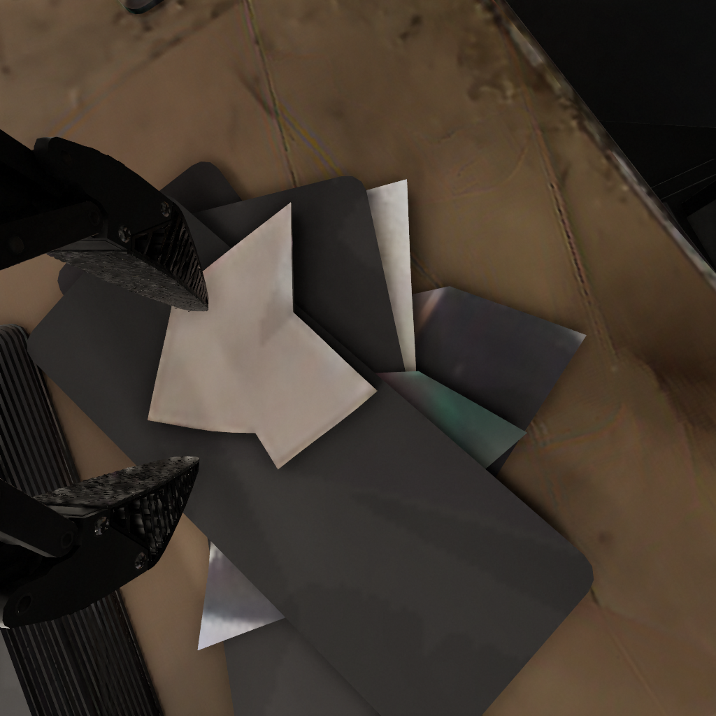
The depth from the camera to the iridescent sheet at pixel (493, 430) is 19.6cm.
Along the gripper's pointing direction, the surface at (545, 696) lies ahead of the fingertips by 4.0cm.
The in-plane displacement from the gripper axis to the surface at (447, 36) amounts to 12.1cm right and 19.8cm up.
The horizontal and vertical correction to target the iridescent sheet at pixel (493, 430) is 13.6cm right and 2.2cm down.
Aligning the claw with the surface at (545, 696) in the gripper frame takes 16.1cm right and 15.2cm down.
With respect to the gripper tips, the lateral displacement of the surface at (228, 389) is 1.0cm right.
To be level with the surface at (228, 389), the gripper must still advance 0.9cm.
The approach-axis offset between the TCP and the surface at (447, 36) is 3.8cm.
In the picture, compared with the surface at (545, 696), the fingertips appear higher.
